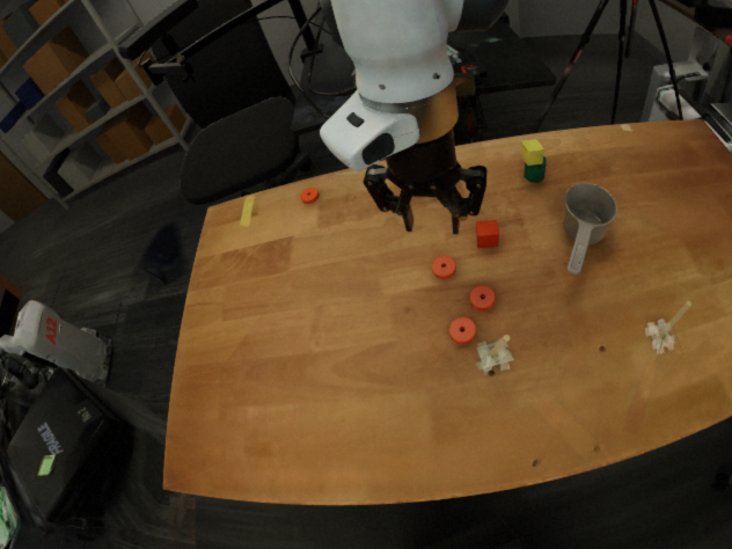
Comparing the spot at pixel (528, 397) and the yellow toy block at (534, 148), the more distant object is the yellow toy block at (534, 148).
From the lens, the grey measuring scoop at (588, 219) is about 0.525 meters away.
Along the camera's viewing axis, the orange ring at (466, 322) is 0.487 meters out.
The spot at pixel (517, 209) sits 0.573 meters from the camera.
